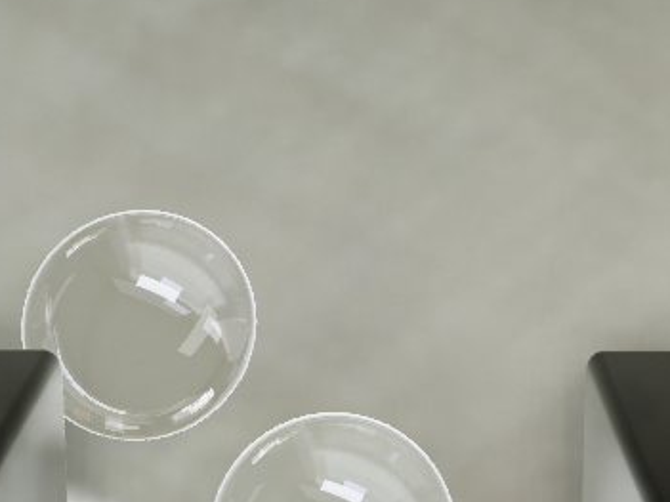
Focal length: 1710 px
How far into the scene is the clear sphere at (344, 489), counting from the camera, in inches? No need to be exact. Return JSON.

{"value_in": 5}

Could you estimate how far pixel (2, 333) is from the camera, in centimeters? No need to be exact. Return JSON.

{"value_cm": 14}

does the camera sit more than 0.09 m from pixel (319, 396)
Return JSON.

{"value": true}

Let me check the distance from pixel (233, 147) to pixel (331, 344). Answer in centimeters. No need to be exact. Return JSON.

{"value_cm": 2}

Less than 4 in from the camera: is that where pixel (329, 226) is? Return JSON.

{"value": false}

